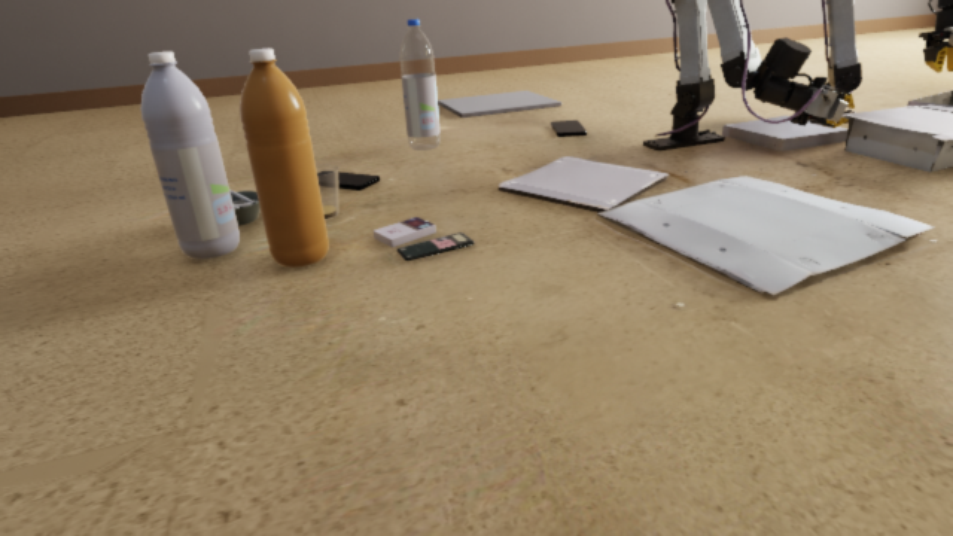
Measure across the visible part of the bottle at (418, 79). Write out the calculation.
True size ≈ 31.6 cm
Edges: (413, 19), (424, 150)
Apparent size = sqrt((424 - 413)^2 + (150 - 19)^2) = 131 px
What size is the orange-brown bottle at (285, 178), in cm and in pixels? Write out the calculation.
True size ≈ 31.5 cm
Edges: (259, 49), (304, 266)
Apparent size = sqrt((304 - 259)^2 + (266 - 49)^2) = 222 px
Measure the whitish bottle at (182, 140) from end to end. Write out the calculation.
True size ≈ 31.4 cm
Edges: (158, 52), (214, 257)
Apparent size = sqrt((214 - 158)^2 + (257 - 52)^2) = 213 px
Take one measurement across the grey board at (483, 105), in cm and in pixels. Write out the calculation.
True size ≈ 36.0 cm
Edges: (447, 109), (547, 98)
Apparent size = sqrt((547 - 447)^2 + (109 - 98)^2) = 101 px
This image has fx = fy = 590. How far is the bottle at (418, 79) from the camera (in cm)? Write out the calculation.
Depth = focal length * true size / apparent size = 590 * 31.6 / 131 = 142.3 cm
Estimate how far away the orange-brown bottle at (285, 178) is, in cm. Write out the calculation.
Depth = focal length * true size / apparent size = 590 * 31.5 / 222 = 83.7 cm
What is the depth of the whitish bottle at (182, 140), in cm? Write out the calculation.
Depth = focal length * true size / apparent size = 590 * 31.4 / 213 = 87.0 cm
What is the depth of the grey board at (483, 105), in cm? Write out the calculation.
Depth = focal length * true size / apparent size = 590 * 36.0 / 101 = 210.3 cm
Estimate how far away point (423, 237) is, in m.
1.012
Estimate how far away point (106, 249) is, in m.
1.039
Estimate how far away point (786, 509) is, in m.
0.462
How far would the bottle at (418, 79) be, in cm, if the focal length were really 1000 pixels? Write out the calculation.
Depth = focal length * true size / apparent size = 1000 * 31.6 / 131 = 241.2 cm
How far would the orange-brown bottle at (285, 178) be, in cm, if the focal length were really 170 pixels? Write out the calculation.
Depth = focal length * true size / apparent size = 170 * 31.5 / 222 = 24.1 cm
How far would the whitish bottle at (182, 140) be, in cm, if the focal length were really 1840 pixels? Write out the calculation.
Depth = focal length * true size / apparent size = 1840 * 31.4 / 213 = 271.2 cm
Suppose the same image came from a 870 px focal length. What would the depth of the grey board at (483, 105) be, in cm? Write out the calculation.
Depth = focal length * true size / apparent size = 870 * 36.0 / 101 = 310.1 cm
